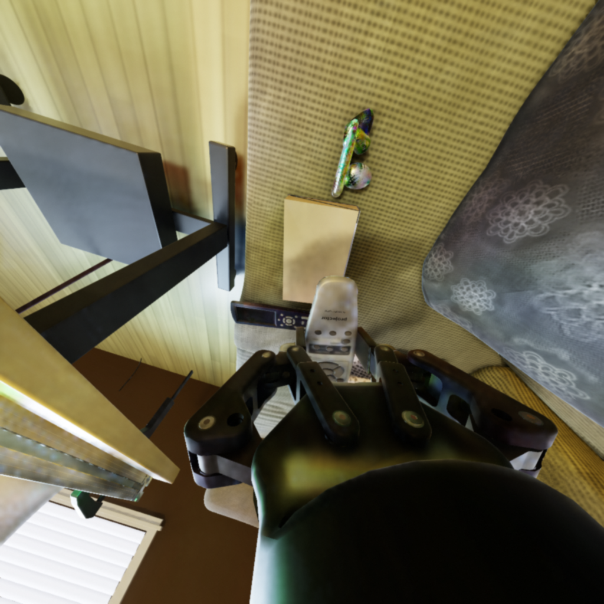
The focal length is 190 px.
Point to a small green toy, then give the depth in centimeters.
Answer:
(354,143), 20.7 centimeters

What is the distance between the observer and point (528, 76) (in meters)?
0.189

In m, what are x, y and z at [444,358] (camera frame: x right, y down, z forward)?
(0.344, 0.136, 0.450)

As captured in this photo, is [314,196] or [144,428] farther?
[144,428]

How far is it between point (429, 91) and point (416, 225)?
146 millimetres

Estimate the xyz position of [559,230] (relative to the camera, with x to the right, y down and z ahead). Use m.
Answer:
(0.243, -0.068, 0.176)

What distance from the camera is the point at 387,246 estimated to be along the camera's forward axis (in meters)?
0.315

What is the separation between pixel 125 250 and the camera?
0.766 metres

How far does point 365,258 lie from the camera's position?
33.0cm

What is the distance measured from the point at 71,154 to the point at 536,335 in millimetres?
1156

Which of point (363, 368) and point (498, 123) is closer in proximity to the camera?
point (498, 123)

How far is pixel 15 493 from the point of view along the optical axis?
0.185 m

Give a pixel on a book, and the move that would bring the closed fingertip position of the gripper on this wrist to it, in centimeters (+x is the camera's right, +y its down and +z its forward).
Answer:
(315, 228), offset (-0.4, -13.7, 10.3)

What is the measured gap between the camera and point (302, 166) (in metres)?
0.255

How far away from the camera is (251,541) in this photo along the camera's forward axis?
125.8 centimetres

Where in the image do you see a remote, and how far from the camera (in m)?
[242, 314], 0.410 m

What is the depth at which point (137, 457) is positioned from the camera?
272 mm

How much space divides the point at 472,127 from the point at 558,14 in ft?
0.262

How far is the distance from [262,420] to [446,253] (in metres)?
0.985
